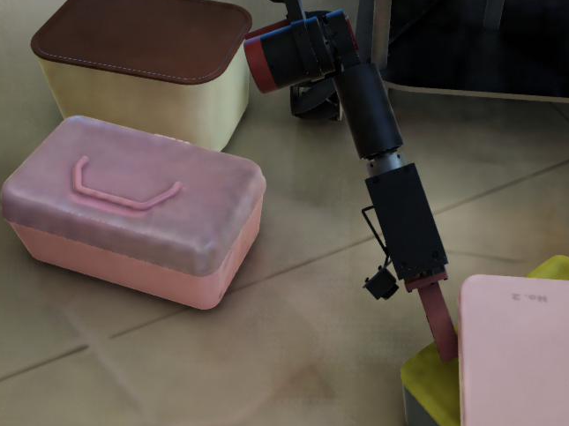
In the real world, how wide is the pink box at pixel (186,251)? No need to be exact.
around 17cm
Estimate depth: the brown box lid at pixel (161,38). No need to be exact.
around 97cm
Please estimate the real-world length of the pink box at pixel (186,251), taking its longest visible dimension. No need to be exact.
around 26cm
